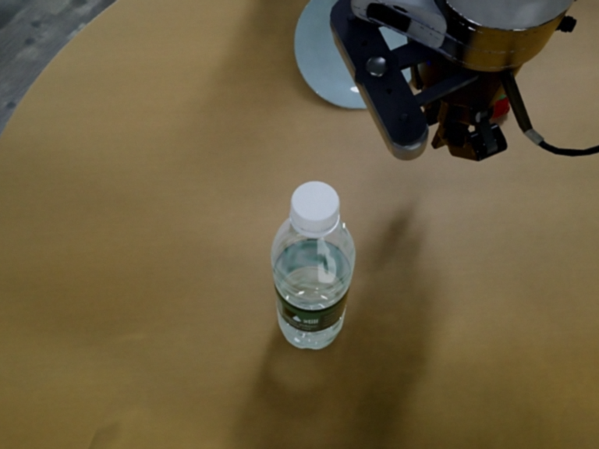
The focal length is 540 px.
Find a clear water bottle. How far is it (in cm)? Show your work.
Position in the image: (308, 308)
Edge pixels: (273, 280), (350, 282)
Size in pixels = sqrt((350 - 273)^2 + (282 - 280)^2) = 77 px
Actual size ≈ 5.7 cm
Distance from the camera = focal length * actual size / size in pixels = 540 * 5.7 / 77 = 40.0 cm
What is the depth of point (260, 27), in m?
0.738
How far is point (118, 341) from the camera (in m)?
0.526
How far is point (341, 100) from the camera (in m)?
0.667
